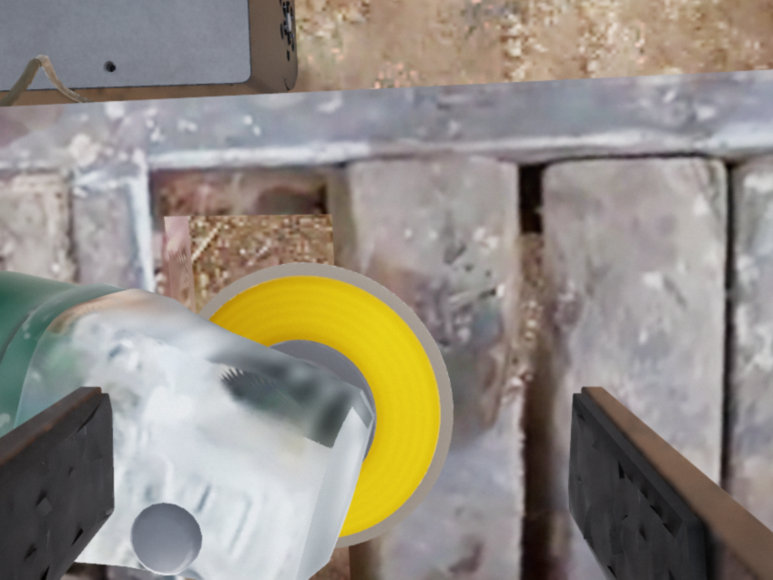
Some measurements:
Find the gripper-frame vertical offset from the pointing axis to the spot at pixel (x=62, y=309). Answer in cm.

1.6 cm up.

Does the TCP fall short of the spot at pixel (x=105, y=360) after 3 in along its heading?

No.

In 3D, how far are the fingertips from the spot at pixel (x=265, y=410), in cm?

About 4.3 cm.

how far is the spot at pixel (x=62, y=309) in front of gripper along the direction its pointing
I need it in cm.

About 4.9 cm.

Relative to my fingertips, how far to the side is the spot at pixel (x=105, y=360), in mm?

62 mm to the left.

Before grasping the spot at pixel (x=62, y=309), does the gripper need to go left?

Yes.

